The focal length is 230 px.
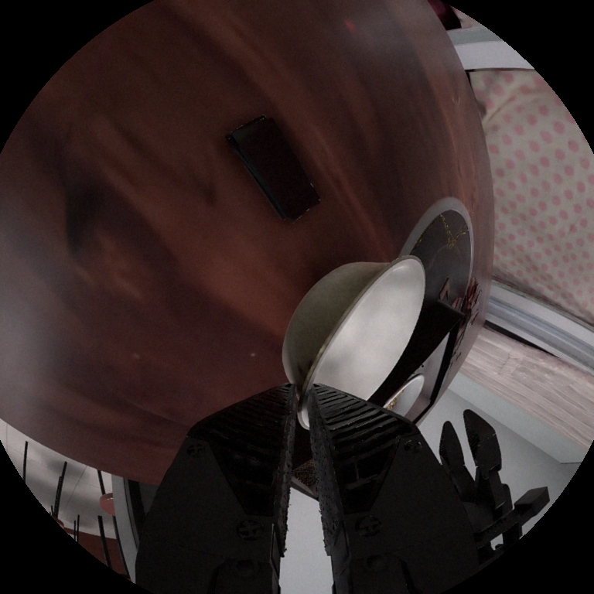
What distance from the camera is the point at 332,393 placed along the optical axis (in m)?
0.078

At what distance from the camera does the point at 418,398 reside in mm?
390

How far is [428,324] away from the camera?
9.58 inches

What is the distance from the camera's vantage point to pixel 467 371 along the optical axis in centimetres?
110.0

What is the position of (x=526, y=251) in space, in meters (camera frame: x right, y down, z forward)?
(0.684, -0.135, 0.420)

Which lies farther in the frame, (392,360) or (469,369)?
(469,369)

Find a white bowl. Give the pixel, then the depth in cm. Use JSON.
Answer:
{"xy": [408, 401], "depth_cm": 24.7}

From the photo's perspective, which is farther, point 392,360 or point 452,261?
point 452,261

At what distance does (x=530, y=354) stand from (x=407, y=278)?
3.034 feet

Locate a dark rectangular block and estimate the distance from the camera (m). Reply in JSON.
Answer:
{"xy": [269, 168], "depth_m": 0.098}

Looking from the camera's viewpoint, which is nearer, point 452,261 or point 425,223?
point 425,223

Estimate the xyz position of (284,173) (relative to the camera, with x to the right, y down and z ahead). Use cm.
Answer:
(-0.6, -6.2, 10.3)

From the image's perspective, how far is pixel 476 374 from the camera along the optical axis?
1013 mm

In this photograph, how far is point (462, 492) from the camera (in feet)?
0.524

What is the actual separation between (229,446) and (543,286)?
2.967 feet

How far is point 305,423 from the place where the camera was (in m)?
0.097

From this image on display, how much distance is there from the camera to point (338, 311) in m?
0.086

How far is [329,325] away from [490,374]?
54.38 inches

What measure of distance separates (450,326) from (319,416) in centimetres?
24.7
